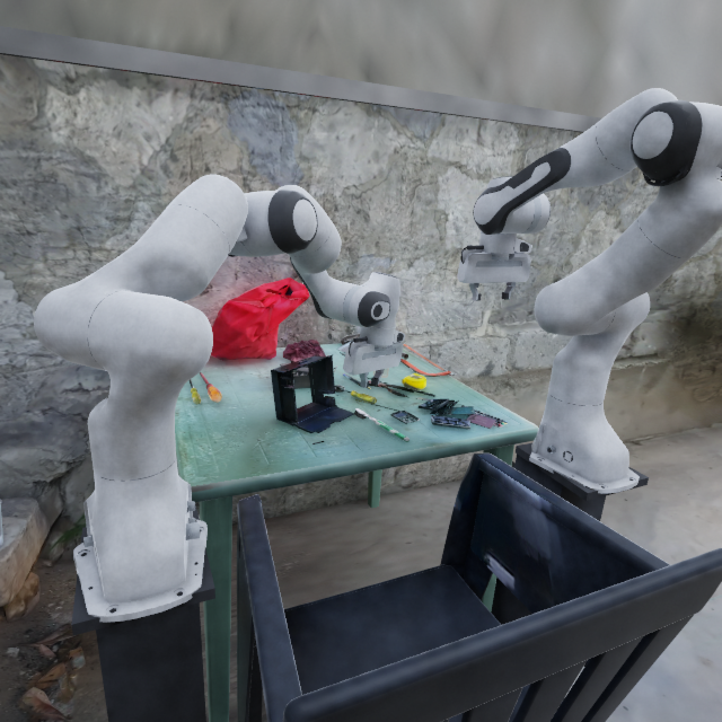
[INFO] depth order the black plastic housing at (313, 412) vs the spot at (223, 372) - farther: The spot at (223, 372)
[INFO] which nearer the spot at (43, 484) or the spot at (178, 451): The spot at (178, 451)
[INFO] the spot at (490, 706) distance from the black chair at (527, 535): 0.4 m
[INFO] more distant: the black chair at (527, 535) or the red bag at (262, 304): The red bag
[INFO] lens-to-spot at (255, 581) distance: 0.7 m
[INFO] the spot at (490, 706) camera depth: 0.6 m
